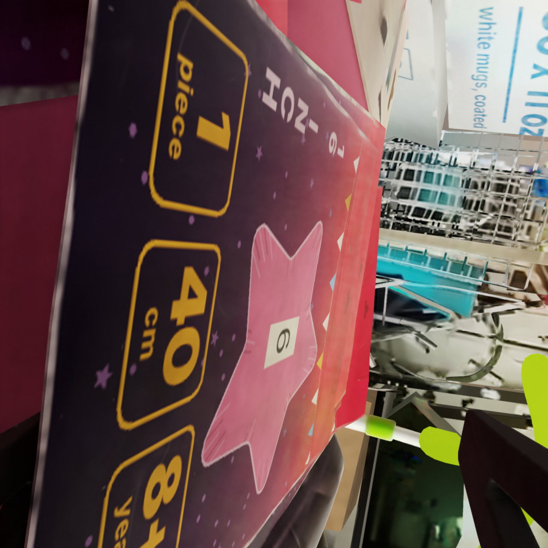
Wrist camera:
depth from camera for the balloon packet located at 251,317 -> 159 mm from the camera.
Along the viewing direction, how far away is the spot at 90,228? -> 86 mm, roughly.
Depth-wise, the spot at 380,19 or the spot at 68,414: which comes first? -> That would be the spot at 68,414.
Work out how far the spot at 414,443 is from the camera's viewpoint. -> It's roughly 1094 mm from the lens.
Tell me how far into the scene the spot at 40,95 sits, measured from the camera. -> Roughly 100 mm.
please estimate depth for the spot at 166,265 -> It's about 110 mm away.
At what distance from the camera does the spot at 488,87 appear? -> It's about 724 mm away.
